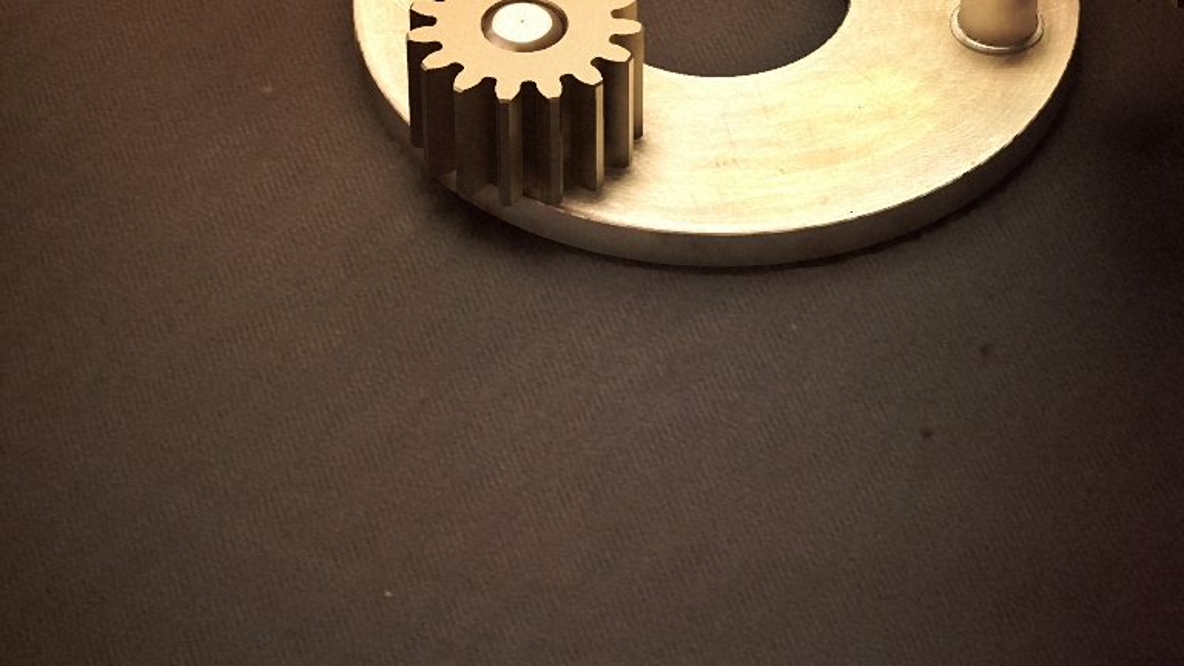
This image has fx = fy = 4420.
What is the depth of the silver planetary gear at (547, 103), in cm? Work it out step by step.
Physical size ≈ 4.2 cm
Opposite edges: (408, 103), (642, 103)
Apparent size = 642 - 408 = 234 px
Depth = focal length × physical size / apparent size = 4420 × 4.2 / 234 = 79.3 cm
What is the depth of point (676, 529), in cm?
74.5
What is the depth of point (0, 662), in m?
0.724
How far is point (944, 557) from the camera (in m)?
0.740
